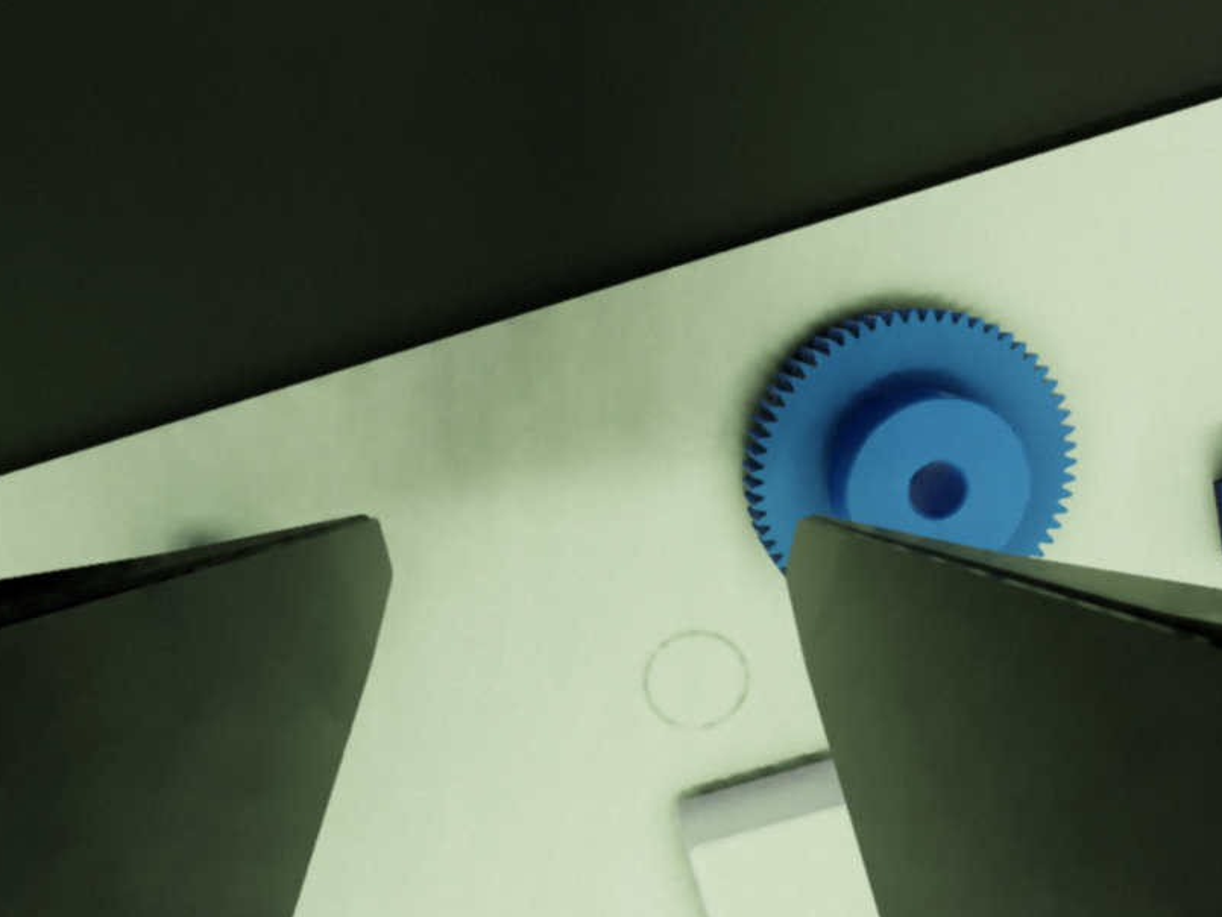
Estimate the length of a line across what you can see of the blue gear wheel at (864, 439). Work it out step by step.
True span ≈ 6.1 cm
Opposite edges: (744, 448), (1071, 425)
Apparent span = √((1071 − 744)² + (448 − 425)²) = 328 px
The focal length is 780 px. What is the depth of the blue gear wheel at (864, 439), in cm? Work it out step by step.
Depth = focal length × true span / apparent span = 780 × 6.1 / 328 = 14.5 cm
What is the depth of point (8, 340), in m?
0.16
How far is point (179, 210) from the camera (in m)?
0.15
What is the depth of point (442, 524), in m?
0.16
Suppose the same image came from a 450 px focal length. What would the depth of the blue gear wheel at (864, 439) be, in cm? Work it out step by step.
Depth = focal length × true span / apparent span = 450 × 6.1 / 328 = 8.4 cm
